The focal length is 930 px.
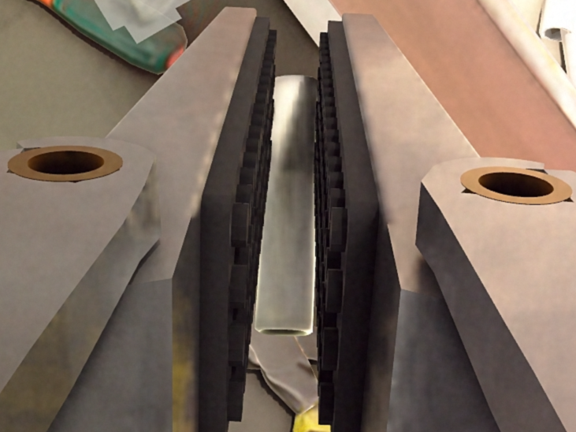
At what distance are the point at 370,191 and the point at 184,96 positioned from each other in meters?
0.025

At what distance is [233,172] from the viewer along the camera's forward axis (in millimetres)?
67

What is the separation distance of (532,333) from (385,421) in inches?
0.76

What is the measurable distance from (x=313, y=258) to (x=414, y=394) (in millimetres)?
76

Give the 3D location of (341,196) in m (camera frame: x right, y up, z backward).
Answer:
(0.004, 0.001, -0.068)

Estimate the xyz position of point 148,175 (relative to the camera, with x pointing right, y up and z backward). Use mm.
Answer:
(-7, 2, -49)

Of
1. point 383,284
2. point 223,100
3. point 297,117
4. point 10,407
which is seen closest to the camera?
point 10,407

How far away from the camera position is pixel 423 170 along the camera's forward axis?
0.066 m

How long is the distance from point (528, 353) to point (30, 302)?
18mm

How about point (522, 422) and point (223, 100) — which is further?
point (223, 100)

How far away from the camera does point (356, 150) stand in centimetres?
7.3

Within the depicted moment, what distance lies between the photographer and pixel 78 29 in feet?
1.100

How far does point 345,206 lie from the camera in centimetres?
6.7

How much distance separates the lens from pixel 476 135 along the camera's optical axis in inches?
7.56

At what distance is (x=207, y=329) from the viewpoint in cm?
6.5

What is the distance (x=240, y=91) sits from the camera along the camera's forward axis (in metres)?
0.089

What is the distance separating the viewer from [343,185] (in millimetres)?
71

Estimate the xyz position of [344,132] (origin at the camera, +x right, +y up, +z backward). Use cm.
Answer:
(0.5, 0.7, -7.8)

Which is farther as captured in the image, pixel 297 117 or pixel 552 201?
pixel 297 117

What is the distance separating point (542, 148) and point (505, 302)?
12.8 centimetres

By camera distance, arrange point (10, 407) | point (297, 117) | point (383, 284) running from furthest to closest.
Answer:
point (297, 117)
point (383, 284)
point (10, 407)
